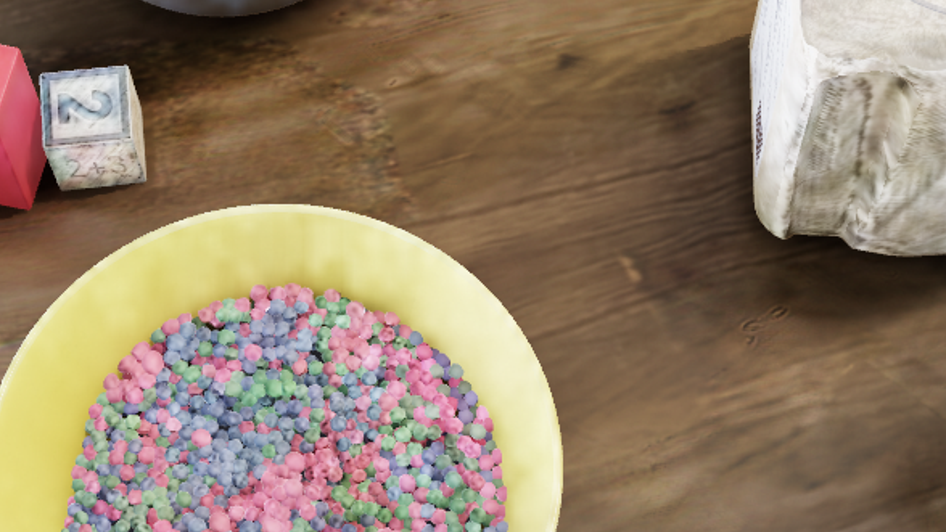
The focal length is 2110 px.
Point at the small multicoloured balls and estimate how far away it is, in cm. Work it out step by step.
Pixel: (383, 420)
Edge pixels: (363, 433), (461, 367)
Apparent size = sqrt((461 - 363)^2 + (433 - 367)^2) = 118 px
Actual size ≈ 3.8 cm
Distance = focal length * actual size / apparent size = 2110 * 3.8 / 118 = 67.9 cm
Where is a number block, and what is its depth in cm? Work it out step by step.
Pixel: (98, 105)
Edge pixels: (86, 69), (98, 186)
Apparent size = sqrt((98 - 86)^2 + (186 - 69)^2) = 118 px
Actual size ≈ 4.0 cm
Distance = focal length * actual size / apparent size = 2110 * 4.0 / 118 = 71.5 cm
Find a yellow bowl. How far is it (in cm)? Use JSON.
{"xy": [126, 296], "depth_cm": 66.5}
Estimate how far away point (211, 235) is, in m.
0.664
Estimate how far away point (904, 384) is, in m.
0.711
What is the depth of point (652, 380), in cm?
71.2
